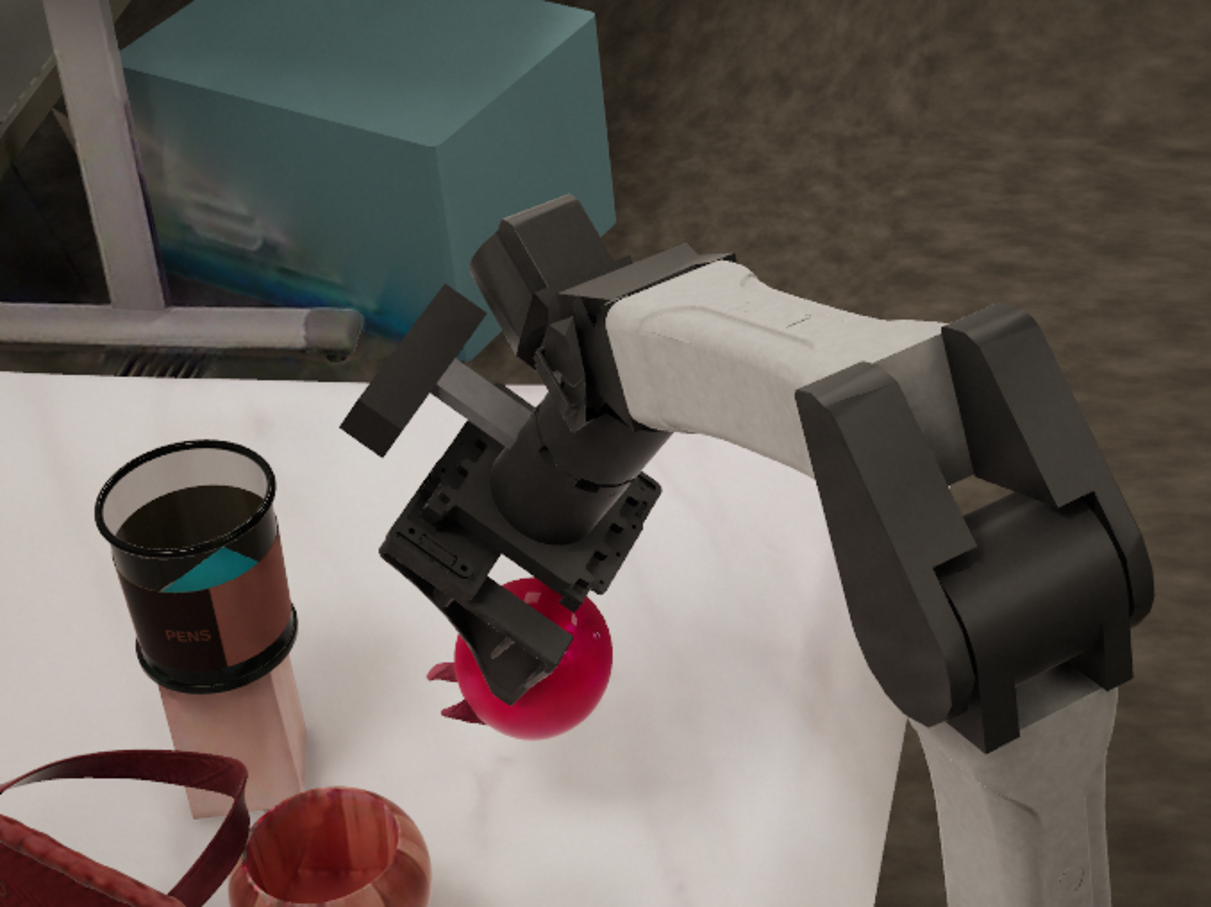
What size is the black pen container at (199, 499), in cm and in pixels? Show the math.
Physical size ≈ 12.9 cm
Edge pixels: (168, 444), (243, 685)
Apparent size = √((243 − 168)² + (685 − 444)²) = 252 px
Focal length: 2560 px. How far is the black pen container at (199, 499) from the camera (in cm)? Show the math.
Distance from the camera = focal length × physical size ÷ apparent size = 2560 × 12.9 ÷ 252 = 131.0 cm
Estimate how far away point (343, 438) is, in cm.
164.3
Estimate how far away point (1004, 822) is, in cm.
91.8
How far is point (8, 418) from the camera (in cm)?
168.6
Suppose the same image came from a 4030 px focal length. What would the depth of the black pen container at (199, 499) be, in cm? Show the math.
Distance from the camera = focal length × physical size ÷ apparent size = 4030 × 12.9 ÷ 252 = 206.3 cm
